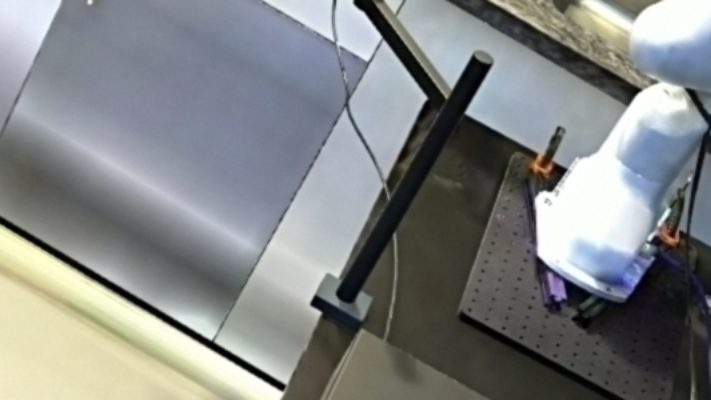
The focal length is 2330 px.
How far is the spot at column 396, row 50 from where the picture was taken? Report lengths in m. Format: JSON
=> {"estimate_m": 2.89}
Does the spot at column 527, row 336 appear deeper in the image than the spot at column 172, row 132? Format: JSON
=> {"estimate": false}
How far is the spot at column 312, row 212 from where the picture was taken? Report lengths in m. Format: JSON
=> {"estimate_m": 3.89}
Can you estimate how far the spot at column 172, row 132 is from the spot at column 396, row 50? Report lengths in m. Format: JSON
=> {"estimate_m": 1.08}
